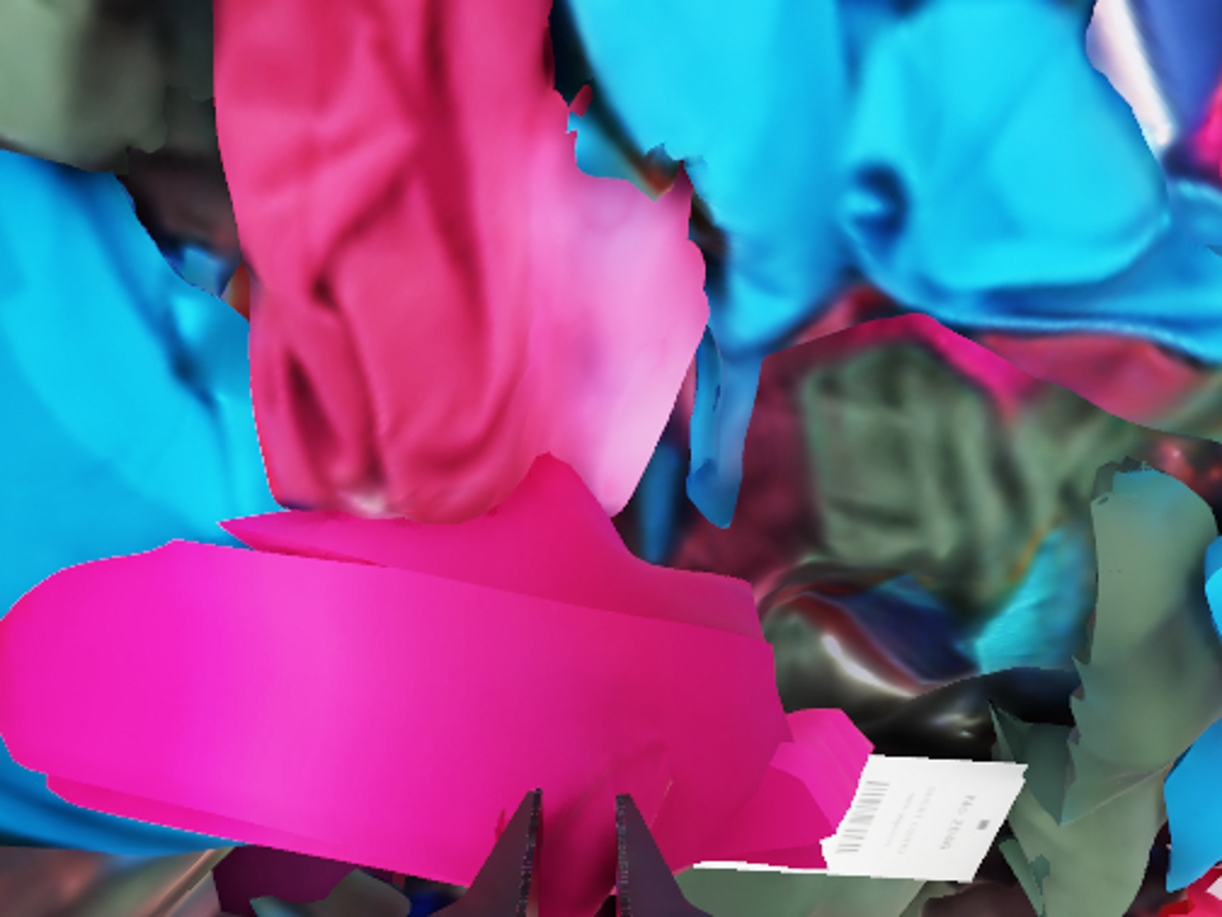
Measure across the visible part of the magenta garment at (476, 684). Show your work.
Real size: about 15.2 cm
Opposite edges: (105, 558), (848, 811)
Size in the image = sqrt((848 - 105)^2 + (811 - 558)^2) = 785 px
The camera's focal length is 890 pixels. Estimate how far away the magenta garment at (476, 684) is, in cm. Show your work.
Depth = focal length * real size / size in the image = 890 * 15.2 / 785 = 17.2 cm
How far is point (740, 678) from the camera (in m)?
0.151
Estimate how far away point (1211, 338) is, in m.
0.184
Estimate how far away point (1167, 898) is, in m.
0.302
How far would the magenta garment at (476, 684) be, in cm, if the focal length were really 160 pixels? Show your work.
Depth = focal length * real size / size in the image = 160 * 15.2 / 785 = 3.1 cm
